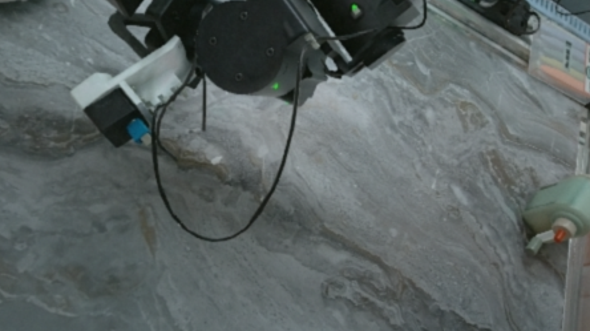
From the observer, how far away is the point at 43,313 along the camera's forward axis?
0.43m

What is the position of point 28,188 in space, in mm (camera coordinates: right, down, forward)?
(-232, 19, 452)

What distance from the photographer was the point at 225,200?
19.61 inches

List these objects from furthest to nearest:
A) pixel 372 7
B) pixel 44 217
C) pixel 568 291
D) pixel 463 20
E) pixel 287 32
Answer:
1. pixel 463 20
2. pixel 568 291
3. pixel 44 217
4. pixel 372 7
5. pixel 287 32

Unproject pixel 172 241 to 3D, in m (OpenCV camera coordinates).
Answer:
(-0.114, 0.072, 0.473)

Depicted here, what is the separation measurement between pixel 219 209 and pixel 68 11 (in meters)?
0.25

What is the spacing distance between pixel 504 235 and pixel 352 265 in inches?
8.69

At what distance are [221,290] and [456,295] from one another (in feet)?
0.90

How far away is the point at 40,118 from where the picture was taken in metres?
0.47

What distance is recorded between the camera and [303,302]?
1.613 feet

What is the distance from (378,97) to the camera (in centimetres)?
58.9

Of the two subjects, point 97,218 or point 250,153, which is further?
point 250,153

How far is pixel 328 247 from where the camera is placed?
0.52m

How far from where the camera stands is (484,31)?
2.337ft

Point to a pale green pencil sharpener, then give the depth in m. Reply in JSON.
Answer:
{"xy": [558, 216], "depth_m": 0.543}

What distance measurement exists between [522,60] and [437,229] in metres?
0.35

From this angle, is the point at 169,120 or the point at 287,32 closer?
the point at 287,32

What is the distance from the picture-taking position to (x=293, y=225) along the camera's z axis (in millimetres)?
511
